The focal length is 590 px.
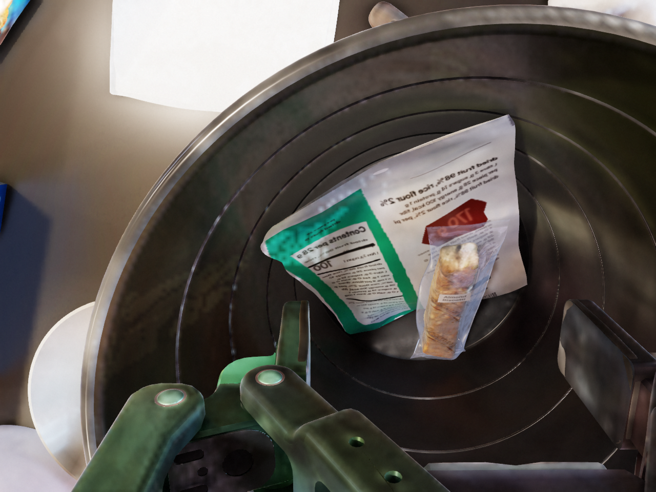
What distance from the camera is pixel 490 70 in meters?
0.221

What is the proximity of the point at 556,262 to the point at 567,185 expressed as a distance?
85 millimetres

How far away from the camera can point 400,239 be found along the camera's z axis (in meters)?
0.358

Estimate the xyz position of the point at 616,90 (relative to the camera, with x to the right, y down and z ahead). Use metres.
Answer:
(0.103, -0.056, 0.212)

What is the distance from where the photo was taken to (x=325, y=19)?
434mm

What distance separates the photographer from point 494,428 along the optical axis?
385mm

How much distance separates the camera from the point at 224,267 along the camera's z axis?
29.2 cm

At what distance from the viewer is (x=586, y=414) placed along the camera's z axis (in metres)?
0.343

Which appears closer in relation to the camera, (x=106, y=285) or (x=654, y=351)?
(x=106, y=285)

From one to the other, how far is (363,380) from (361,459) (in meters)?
0.359

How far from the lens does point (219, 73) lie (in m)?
0.447

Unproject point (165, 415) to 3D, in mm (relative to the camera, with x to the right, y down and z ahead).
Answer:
(-29, 30, 104)

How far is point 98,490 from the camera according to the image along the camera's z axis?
0.087 meters

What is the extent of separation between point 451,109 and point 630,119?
82 mm

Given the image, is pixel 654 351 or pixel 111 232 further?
pixel 111 232

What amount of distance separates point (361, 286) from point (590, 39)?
9.83 inches

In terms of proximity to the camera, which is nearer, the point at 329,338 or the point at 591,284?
the point at 591,284
